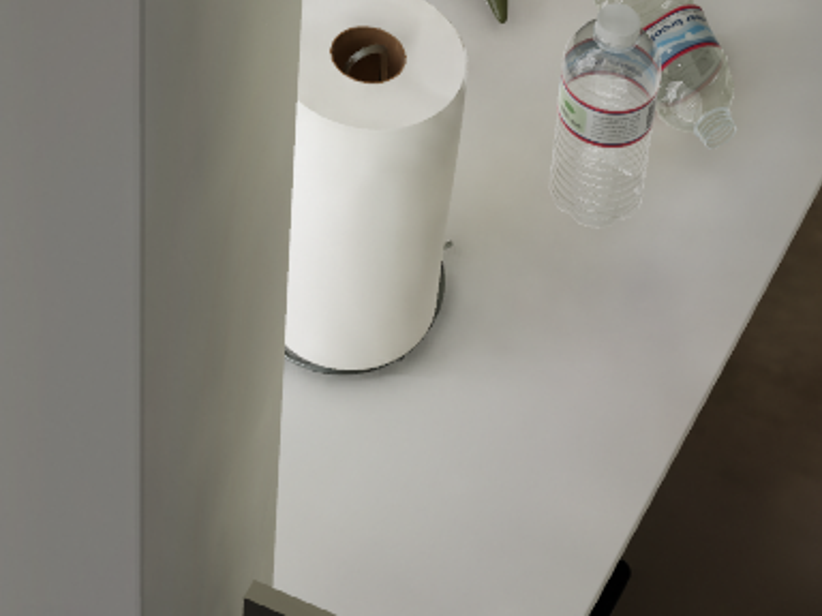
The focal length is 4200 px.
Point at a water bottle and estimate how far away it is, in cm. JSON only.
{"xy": [606, 144], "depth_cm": 277.6}
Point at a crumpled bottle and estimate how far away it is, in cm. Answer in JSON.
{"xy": [696, 97], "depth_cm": 286.1}
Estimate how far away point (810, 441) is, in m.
3.64
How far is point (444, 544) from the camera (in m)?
2.71
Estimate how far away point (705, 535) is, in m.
3.58
